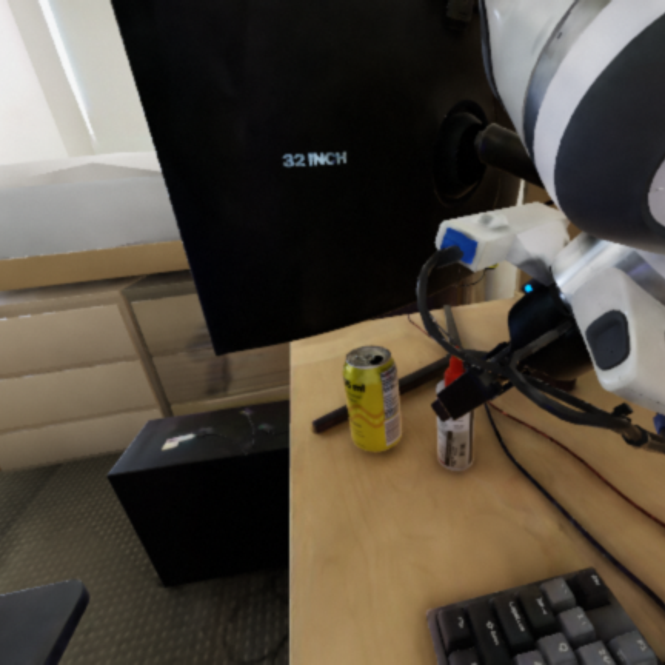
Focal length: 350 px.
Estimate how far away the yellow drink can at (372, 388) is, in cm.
43.0
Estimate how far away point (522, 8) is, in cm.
16.2
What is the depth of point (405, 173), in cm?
43.8
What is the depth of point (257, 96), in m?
0.33
